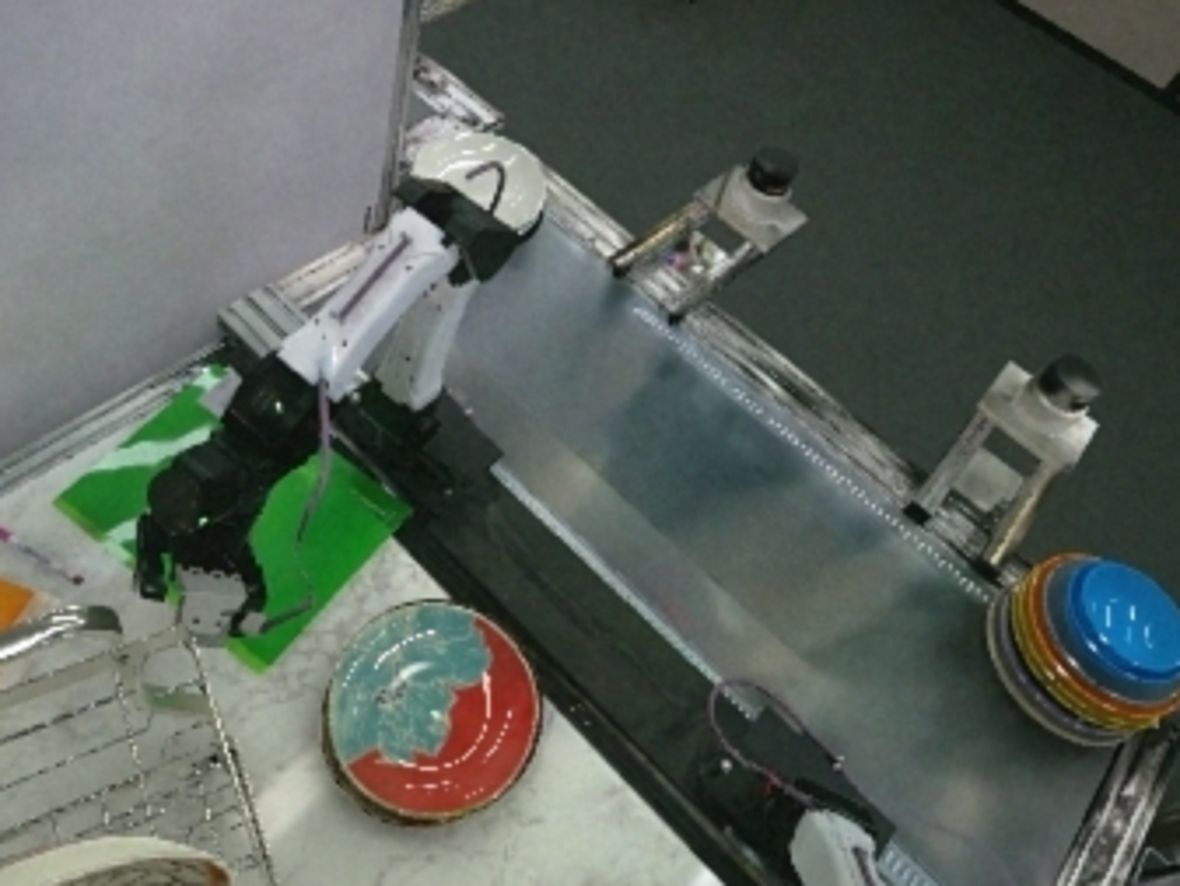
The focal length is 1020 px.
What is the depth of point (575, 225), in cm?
159.8
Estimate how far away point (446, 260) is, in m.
0.936
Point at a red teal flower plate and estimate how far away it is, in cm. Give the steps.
Location: (432, 726)
Edges: (434, 602), (434, 818)
Span in pixels = 818 - 602 = 216 px
Physical span ≈ 21.6 cm
Depth = focal length × physical span / span in pixels = 1020 × 21.6 / 216 = 102.0 cm
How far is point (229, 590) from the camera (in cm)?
89.2
